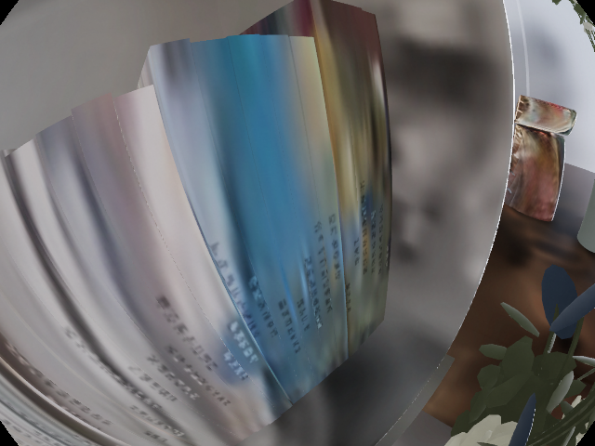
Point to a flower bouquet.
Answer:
(524, 377)

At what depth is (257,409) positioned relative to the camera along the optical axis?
0.130 metres

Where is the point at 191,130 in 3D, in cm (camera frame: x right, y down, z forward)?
(-3.2, -2.8, 6.7)

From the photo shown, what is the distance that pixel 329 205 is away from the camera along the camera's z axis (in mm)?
115

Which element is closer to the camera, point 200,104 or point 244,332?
point 200,104

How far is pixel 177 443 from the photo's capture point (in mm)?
93

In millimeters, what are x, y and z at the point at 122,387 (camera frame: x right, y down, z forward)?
(-74, 70, 68)

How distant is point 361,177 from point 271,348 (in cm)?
10.4

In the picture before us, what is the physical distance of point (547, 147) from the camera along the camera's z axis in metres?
0.205

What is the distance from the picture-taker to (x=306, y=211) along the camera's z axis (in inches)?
4.22

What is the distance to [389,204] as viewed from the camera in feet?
0.509

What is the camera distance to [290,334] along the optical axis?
128 millimetres

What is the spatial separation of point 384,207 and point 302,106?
9.1 cm

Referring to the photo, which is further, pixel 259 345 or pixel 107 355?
pixel 259 345

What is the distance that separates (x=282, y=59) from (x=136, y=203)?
0.070 m

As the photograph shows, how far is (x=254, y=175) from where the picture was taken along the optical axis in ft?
0.281

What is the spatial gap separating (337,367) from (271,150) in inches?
7.36

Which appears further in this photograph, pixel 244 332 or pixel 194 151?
pixel 244 332

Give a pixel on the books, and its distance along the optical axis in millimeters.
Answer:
(365,113), 114 millimeters
